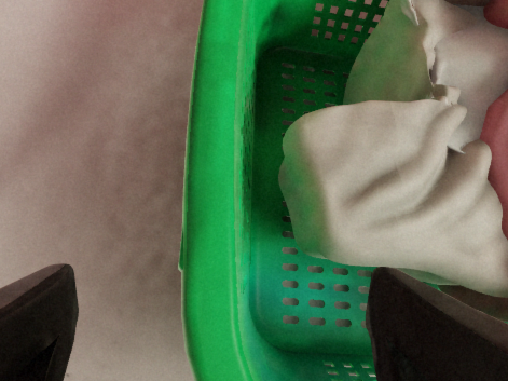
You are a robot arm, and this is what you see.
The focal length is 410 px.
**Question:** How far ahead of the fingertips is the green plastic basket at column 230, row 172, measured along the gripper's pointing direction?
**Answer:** 61 millimeters more.

